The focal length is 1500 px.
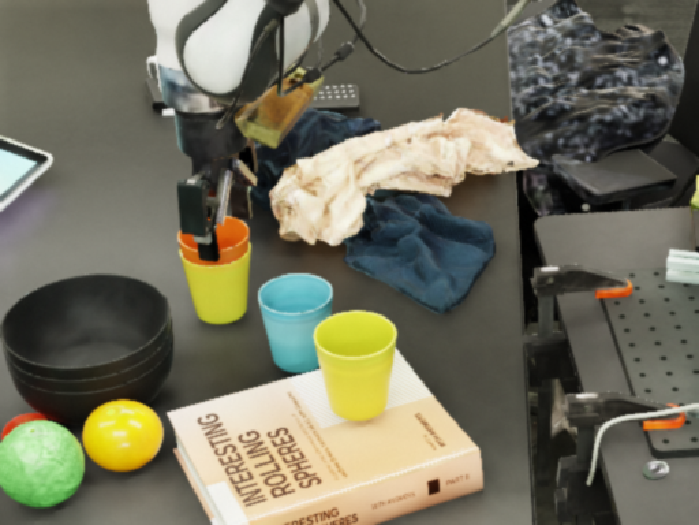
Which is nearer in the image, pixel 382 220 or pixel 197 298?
pixel 197 298

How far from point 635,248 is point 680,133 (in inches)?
36.33

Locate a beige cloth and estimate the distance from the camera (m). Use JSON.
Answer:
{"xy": [299, 204], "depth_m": 1.737}

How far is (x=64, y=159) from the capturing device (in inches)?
79.18

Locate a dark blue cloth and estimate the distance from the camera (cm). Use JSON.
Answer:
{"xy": [425, 229], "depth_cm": 175.1}

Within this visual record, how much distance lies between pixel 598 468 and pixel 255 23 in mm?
511

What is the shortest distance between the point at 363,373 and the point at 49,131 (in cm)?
87.4

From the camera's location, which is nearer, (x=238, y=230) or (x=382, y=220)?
(x=238, y=230)

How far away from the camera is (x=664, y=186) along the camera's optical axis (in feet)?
6.424

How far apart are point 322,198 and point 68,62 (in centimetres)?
69.2

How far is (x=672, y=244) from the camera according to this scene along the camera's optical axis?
5.411 feet

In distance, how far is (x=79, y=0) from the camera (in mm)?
2503

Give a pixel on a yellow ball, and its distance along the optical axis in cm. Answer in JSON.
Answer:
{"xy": [130, 424], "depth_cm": 141.6}

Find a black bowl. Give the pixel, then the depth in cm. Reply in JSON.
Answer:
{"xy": [41, 332], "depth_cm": 155.5}

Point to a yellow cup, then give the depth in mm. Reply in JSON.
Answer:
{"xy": [344, 368], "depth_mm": 1375}

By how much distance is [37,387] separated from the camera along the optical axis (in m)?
1.452

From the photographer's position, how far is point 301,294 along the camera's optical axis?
1.585 metres

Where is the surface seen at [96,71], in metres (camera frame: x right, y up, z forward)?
(-0.381, 0.287, 2.252)

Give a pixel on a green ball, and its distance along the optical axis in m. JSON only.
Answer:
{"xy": [41, 469], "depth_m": 1.366}

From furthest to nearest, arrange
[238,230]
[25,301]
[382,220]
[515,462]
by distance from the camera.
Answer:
[382,220] → [238,230] → [25,301] → [515,462]

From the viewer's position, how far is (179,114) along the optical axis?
1521 mm

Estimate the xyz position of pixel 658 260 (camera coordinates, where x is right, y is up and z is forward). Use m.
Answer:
(0.335, 0.002, 1.621)

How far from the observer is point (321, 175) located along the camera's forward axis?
178.4 centimetres
